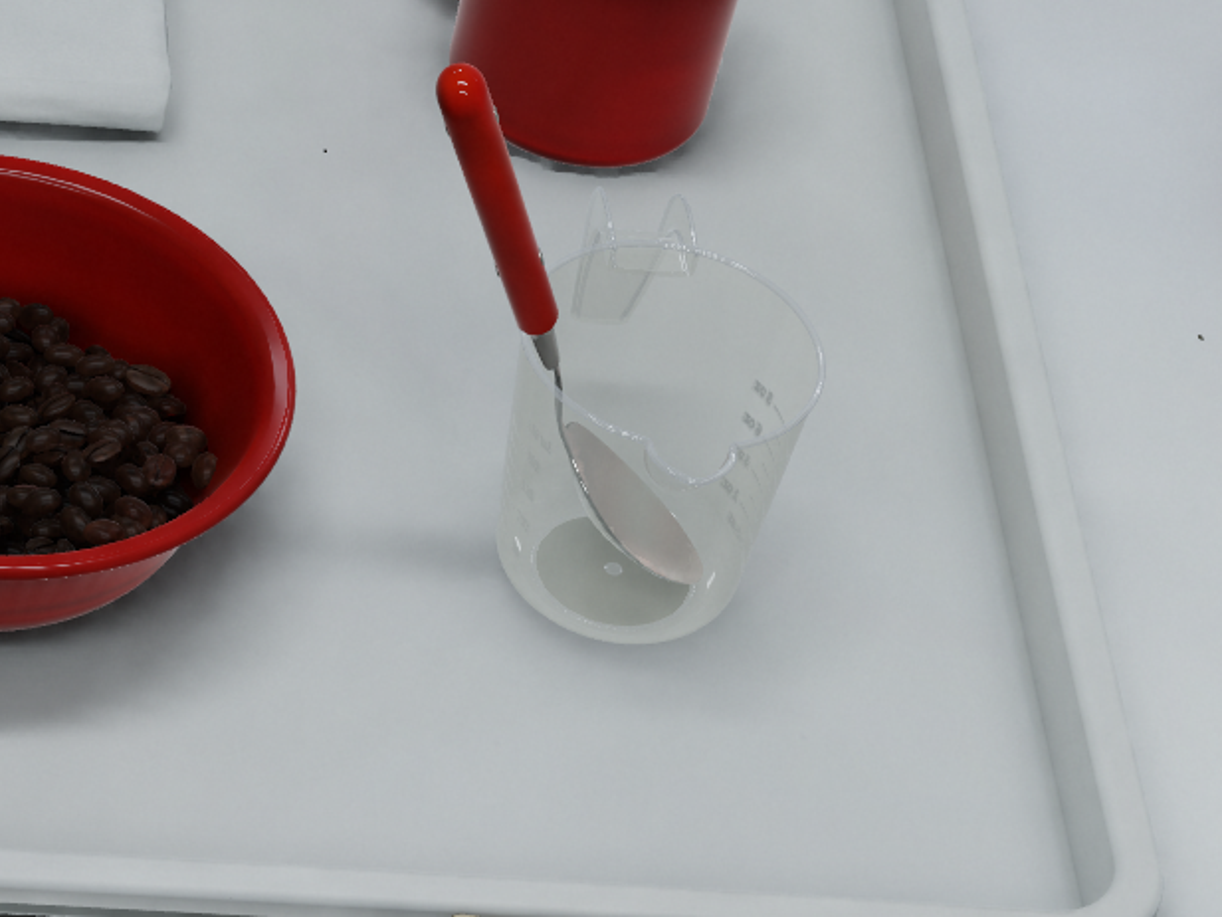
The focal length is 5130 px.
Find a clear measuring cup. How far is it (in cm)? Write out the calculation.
Location: (672, 385)
Edge pixels: (557, 623), (716, 253)
Apparent span = √((716 - 557)² + (623 - 253)²) = 403 px
True span ≈ 10.9 cm
Distance from the camera = focal length · true span / apparent span = 5130 · 10.9 / 403 = 138.8 cm
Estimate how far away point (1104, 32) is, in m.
1.657
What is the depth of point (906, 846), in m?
1.354
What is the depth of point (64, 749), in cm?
131.4
